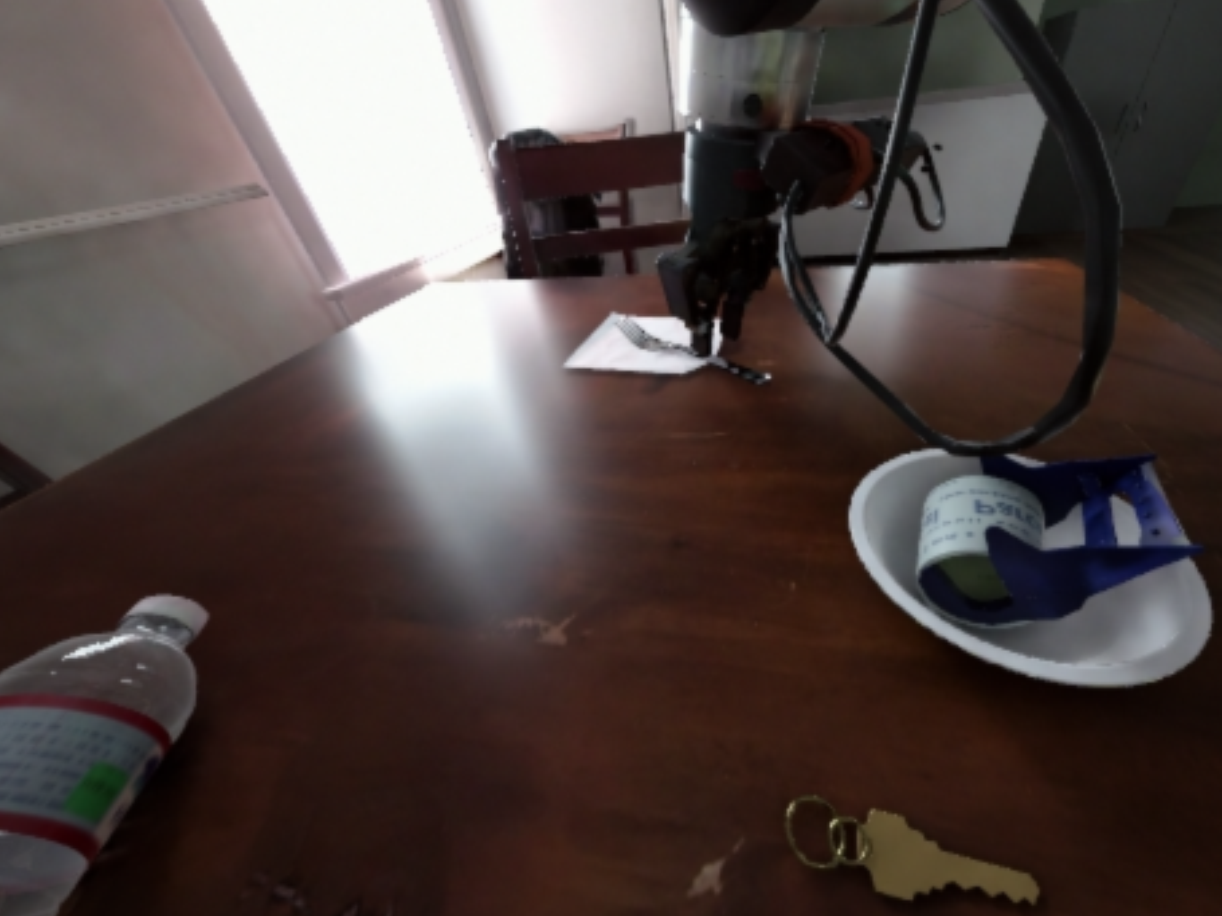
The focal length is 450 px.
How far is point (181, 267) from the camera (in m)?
0.92
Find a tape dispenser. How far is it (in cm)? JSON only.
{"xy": [995, 535], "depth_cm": 17.9}
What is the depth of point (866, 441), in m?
0.33
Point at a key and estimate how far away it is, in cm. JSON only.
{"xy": [914, 858], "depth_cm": 15.1}
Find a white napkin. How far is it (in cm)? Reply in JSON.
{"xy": [613, 355], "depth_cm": 49.3}
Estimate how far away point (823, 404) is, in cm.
38.0
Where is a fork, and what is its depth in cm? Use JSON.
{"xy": [756, 377], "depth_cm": 41.9}
